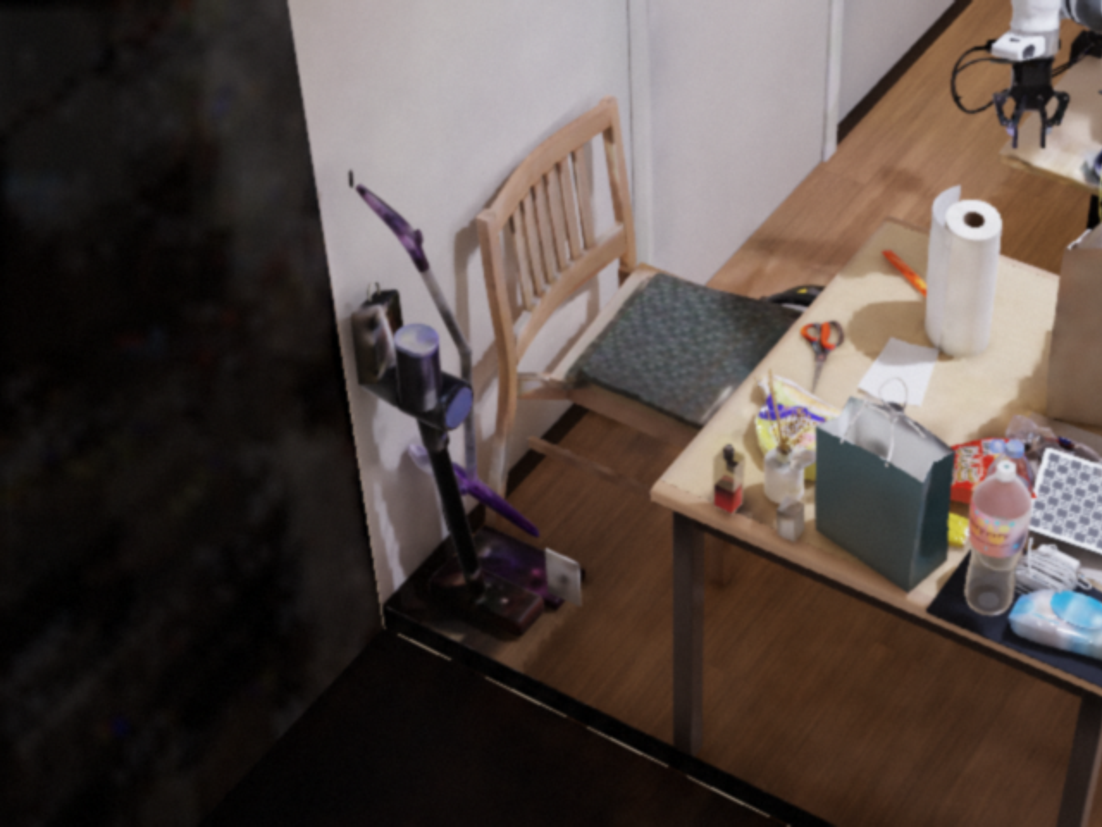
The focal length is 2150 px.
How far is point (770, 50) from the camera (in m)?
5.220
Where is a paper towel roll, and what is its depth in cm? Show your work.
Pixel: (947, 319)
Opposite edges: (952, 356), (969, 200)
Apparent span = √((969 − 952)² + (356 − 200)²) = 157 px
True span ≈ 30.3 cm
Distance from the camera = focal length × true span ÷ apparent span = 2150 × 30.3 ÷ 157 = 414.9 cm
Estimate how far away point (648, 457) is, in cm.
494.6
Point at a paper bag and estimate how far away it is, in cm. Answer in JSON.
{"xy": [1092, 316], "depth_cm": 376.1}
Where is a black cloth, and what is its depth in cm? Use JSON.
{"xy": [990, 626], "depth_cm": 355.0}
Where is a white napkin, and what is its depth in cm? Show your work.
Pixel: (918, 366)
Opposite edges: (875, 362), (928, 380)
Apparent span = √((928 − 875)² + (380 − 362)²) = 56 px
True span ≈ 10.8 cm
Distance from the camera = focal length × true span ÷ apparent span = 2150 × 10.8 ÷ 56 = 414.6 cm
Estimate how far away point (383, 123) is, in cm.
389.1
